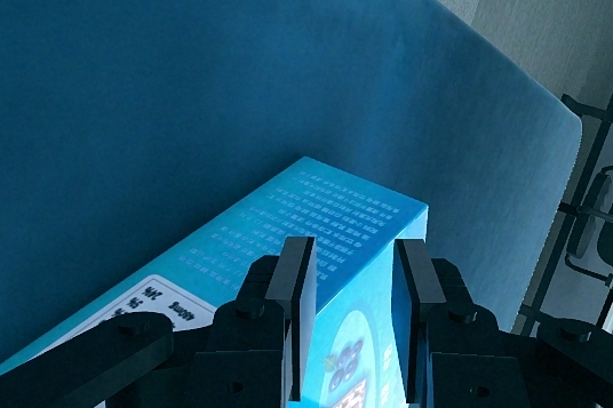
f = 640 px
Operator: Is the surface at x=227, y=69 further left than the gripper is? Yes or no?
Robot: Yes
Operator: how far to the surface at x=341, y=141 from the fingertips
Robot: 124 millimeters
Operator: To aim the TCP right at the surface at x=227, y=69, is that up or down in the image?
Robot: Up
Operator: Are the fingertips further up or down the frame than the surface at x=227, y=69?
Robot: Down
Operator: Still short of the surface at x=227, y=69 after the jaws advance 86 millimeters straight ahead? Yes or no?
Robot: No
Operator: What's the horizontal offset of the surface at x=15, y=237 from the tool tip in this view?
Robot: Left: 81 millimeters
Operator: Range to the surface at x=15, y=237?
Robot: 152 millimeters
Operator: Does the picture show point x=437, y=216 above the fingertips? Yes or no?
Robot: Yes
